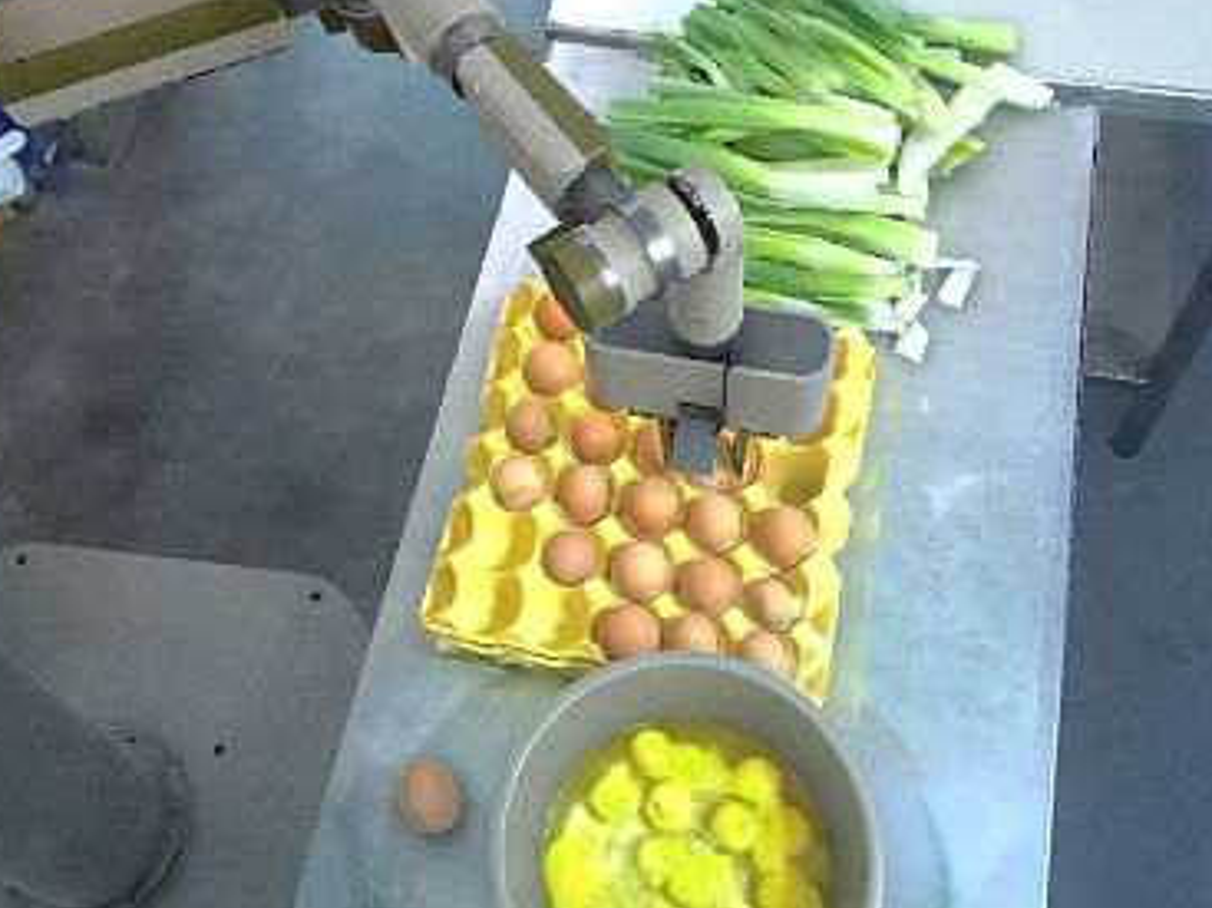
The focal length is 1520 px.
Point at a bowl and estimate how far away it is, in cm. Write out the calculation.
Location: (665, 833)
Edge pixels: (489, 858), (885, 858)
Apparent size = 885 - 489 = 396 px
Physical size ≈ 25.1 cm
Depth = focal length × physical size / apparent size = 1520 × 25.1 / 396 = 96.3 cm
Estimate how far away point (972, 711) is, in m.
1.079
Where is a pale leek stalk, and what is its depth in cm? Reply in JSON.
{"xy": [969, 113], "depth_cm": 129.0}
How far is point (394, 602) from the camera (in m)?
1.174
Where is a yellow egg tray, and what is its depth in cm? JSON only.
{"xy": [500, 612], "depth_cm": 114.0}
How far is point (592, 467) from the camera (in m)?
1.140
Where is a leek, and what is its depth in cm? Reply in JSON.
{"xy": [853, 4], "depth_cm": 135.0}
